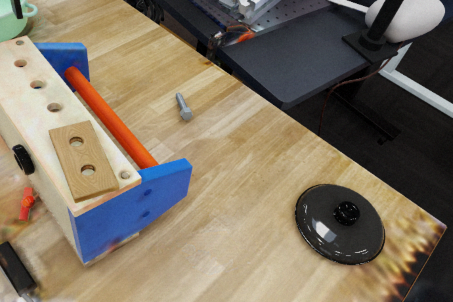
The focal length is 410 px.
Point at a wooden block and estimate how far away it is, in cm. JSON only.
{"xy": [88, 155], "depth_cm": 38.3}
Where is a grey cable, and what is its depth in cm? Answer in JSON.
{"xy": [16, 266], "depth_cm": 42.4}
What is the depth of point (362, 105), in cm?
176.9
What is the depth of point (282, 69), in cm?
69.8
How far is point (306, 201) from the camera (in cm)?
52.8
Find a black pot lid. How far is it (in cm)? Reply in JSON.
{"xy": [342, 228], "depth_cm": 50.7}
